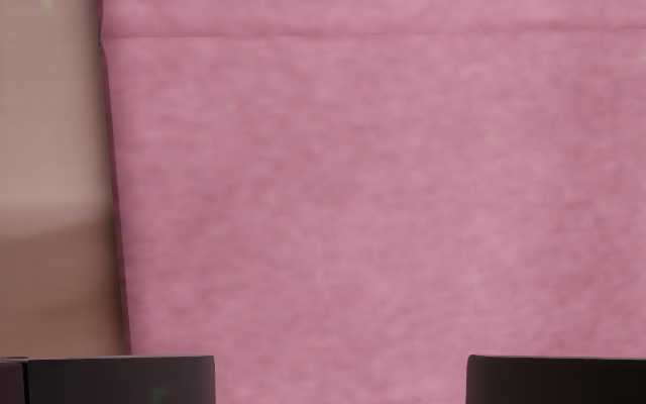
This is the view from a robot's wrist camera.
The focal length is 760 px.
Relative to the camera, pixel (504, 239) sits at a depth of 6.3 in.
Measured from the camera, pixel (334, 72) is 5.8 in away.
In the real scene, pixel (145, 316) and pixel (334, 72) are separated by 2.3 in, point to point.
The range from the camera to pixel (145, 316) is 5.7 in.
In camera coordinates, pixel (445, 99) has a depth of 6.0 in.
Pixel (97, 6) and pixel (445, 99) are 2.7 in apart.
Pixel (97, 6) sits 5.4 in from the camera.
